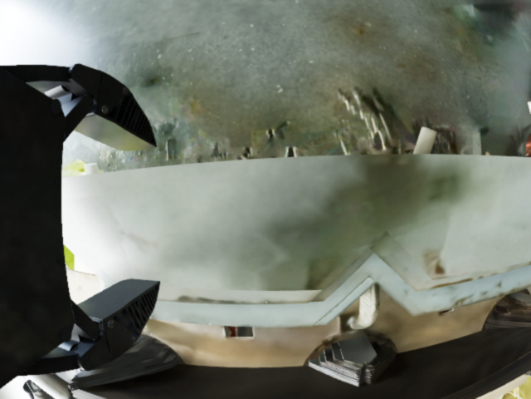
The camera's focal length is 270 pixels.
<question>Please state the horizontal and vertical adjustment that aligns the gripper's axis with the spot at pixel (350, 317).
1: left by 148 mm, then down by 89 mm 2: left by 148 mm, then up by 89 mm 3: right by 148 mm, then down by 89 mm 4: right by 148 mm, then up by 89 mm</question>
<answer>3</answer>
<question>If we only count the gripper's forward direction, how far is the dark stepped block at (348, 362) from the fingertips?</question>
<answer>9 mm.</answer>
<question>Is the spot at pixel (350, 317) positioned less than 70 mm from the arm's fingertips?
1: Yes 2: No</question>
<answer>2</answer>
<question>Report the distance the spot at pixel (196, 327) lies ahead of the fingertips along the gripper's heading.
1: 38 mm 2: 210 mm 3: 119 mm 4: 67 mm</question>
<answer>1</answer>
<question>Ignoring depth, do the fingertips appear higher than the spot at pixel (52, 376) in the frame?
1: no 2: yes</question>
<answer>2</answer>
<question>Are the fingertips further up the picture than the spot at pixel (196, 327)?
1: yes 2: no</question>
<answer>1</answer>
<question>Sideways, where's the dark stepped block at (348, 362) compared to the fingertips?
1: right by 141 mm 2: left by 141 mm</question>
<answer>1</answer>
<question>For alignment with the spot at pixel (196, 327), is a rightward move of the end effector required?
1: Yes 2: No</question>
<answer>1</answer>
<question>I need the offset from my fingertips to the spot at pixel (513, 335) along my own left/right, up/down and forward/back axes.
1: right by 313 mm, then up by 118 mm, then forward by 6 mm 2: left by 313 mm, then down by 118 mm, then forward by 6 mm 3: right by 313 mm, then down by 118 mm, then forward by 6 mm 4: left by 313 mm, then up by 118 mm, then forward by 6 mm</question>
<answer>3</answer>
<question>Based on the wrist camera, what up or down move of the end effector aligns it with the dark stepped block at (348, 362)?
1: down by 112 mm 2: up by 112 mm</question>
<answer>1</answer>
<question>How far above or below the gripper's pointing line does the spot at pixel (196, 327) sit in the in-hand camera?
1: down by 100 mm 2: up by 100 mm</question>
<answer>1</answer>
